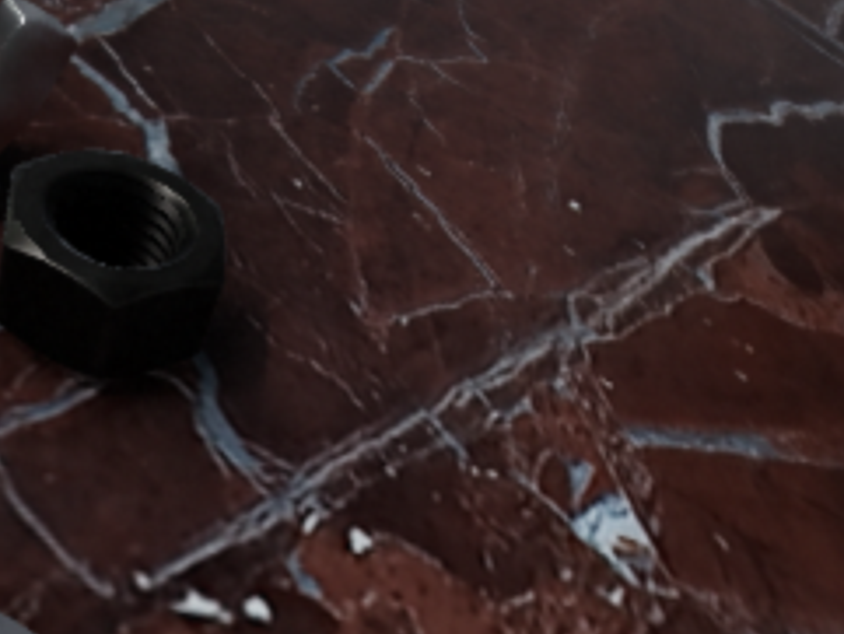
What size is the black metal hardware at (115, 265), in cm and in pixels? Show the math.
Real size ≈ 2.3 cm
Opposite edges: (0, 249), (224, 281)
Apparent size = √((224 − 0)² + (281 − 249)²) = 226 px
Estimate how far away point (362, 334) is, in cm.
14.8
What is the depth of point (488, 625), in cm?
12.3
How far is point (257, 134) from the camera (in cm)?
17.1
